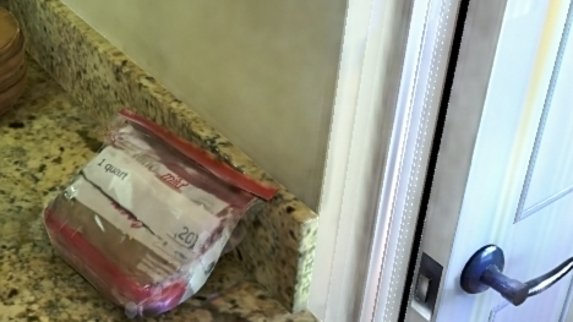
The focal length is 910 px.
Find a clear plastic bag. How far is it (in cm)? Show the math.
Pixel: (132, 187)
Edge pixels: (91, 286), (200, 146)
Apparent size = √((200 − 91)² + (286 − 146)²) = 177 px
True size ≈ 15.8 cm
Depth = focal length × true size ÷ apparent size = 910 × 15.8 ÷ 177 = 81.2 cm
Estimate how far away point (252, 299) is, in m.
0.81
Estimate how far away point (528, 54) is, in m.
0.77
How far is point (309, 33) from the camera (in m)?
0.73
